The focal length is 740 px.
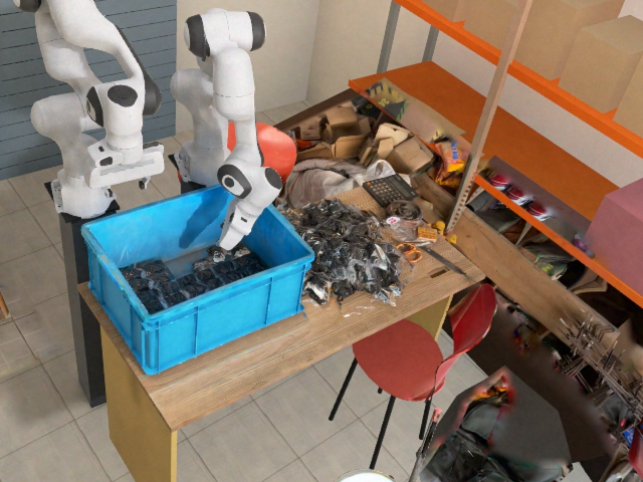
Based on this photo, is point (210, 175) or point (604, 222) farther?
point (604, 222)

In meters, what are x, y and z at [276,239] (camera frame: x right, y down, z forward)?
(-0.139, -0.005, 2.292)

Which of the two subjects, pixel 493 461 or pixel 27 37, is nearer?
pixel 493 461

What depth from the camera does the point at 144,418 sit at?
2255 millimetres

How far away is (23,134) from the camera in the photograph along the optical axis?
12.034ft

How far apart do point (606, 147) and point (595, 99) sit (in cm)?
65.6

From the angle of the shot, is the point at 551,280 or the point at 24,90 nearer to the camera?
the point at 551,280

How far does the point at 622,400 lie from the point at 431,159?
1219 millimetres

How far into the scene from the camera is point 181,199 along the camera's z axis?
7.428 feet

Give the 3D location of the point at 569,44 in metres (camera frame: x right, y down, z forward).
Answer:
(0.864, -0.685, 2.570)

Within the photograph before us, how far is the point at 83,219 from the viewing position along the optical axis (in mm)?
2243

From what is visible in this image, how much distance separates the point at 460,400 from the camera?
2.763 meters

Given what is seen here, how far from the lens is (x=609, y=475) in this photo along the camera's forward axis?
102.53 inches

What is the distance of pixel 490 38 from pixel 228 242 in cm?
135.7

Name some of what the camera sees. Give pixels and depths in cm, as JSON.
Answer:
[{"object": "black calculator", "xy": [397, 189], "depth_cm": 284.7}, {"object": "packet", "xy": [368, 285], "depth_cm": 240.8}, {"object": "blue plastic bin", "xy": [280, 286], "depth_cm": 217.2}]

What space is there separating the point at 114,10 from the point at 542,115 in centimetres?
208.5

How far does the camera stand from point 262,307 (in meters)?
2.186

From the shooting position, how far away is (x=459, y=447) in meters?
2.662
